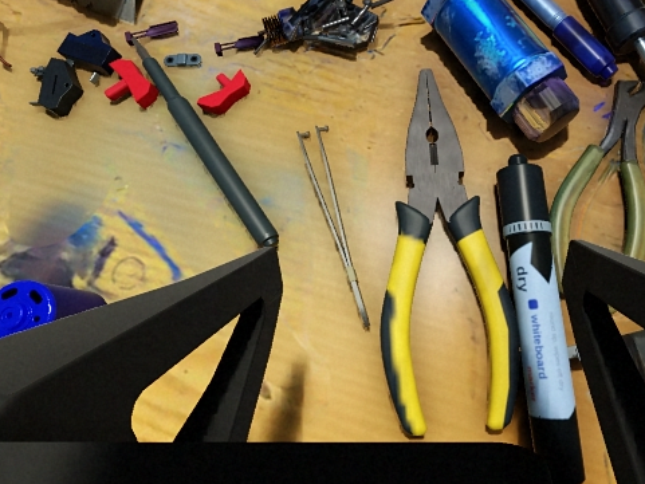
Give me the depth of the point at [345, 418]. -> 19.4 centimeters
From where this photo was taken, how far away is the point at [46, 89]? -> 25.3 centimeters
What's the distance from my viewpoint to the black precision screwdriver near [191, 126]? -> 22.9 centimeters
camera to the point at [205, 180] distance pls -> 23.4 centimeters
I need to know which is nearer the camera, the point at [350, 205] or the point at [51, 6]. -> the point at [350, 205]
Estimate how far from the lens the point at [612, 63] is. -> 19.2 centimeters
What depth would a depth sensor at the camera report for the point at [326, 432]? -> 19.5 centimeters
Determine the distance from the black precision screwdriver near [191, 126] to the point at [326, 432]. -> 15.1 centimeters
